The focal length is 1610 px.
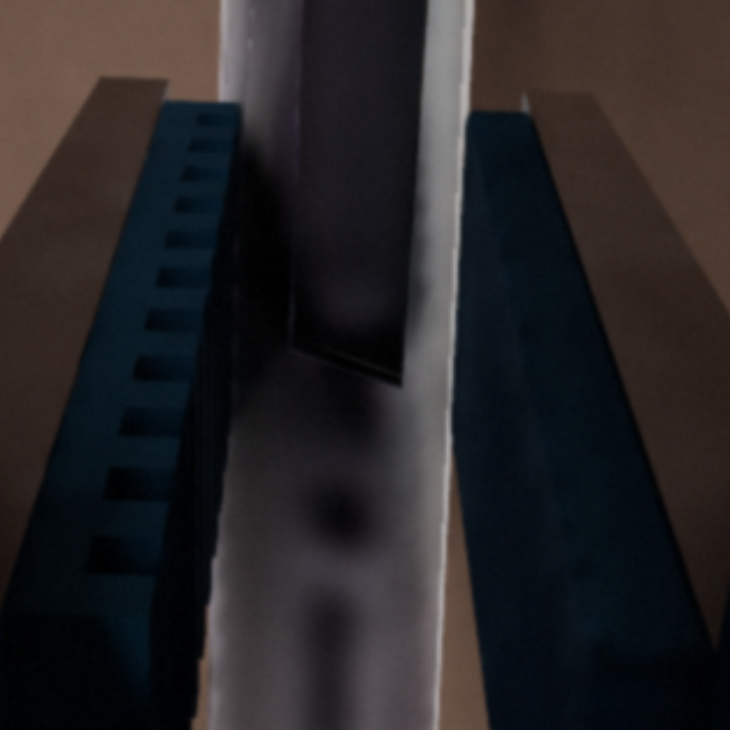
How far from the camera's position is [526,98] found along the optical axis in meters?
0.085

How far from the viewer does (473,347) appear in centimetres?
7.6

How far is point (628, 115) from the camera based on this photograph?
22.3cm

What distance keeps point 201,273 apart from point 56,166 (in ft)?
0.041

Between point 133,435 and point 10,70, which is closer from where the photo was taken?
point 133,435

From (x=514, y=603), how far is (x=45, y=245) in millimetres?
23

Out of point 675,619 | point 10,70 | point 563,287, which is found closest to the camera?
point 675,619

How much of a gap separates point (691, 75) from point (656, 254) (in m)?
0.164

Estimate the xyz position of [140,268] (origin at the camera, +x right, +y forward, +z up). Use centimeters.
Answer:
(-0.9, 6.3, 0.4)

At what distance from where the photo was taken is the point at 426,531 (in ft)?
0.282

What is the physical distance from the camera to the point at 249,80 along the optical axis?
8.4 centimetres

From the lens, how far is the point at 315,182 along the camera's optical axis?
3.20 inches

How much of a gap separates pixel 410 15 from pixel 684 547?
0.042 m

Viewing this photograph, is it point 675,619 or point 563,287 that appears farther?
point 563,287

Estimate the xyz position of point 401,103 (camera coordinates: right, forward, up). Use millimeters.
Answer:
(2, 81, 13)

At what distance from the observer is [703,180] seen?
22.5 centimetres

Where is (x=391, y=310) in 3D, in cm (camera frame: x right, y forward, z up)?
(0.1, 8.2, 0.3)

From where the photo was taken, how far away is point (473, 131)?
82 millimetres

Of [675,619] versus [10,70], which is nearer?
[675,619]

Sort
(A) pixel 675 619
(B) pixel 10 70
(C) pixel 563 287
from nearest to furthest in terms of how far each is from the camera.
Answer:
(A) pixel 675 619, (C) pixel 563 287, (B) pixel 10 70

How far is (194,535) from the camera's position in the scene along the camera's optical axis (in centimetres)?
6.0

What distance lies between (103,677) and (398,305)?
0.137 ft

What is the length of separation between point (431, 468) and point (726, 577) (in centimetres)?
4.2
